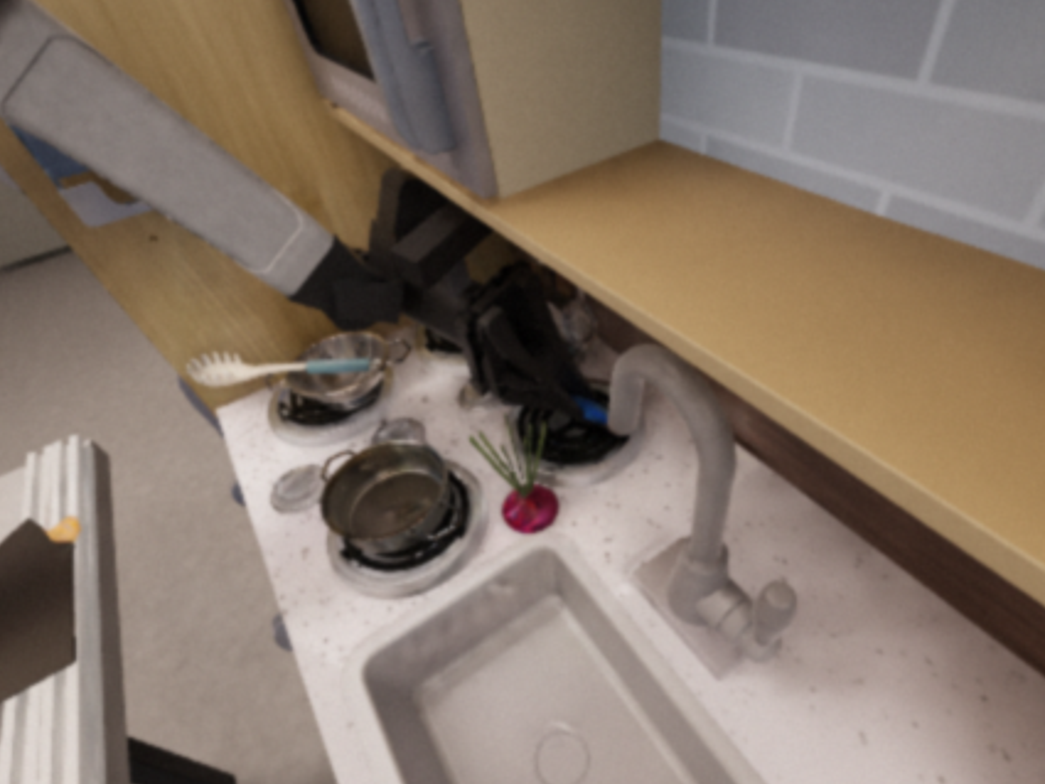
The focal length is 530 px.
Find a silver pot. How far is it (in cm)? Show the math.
Position in the image: (406, 507)
Edges: (322, 515), (447, 477)
Span in pixels = sqrt((447 - 322)^2 + (515 - 477)^2) = 131 px
Actual span: about 9.9 cm
Distance = focal length * actual span / span in pixels = 530 * 9.9 / 131 = 40.1 cm
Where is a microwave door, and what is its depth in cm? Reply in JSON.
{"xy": [402, 84], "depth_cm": 25.5}
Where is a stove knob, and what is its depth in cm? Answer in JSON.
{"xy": [303, 478], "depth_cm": 47.7}
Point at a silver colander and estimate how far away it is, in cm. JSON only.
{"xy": [345, 392], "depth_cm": 48.8}
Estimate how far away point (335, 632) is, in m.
0.390
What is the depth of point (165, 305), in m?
0.496
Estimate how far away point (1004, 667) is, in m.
0.333
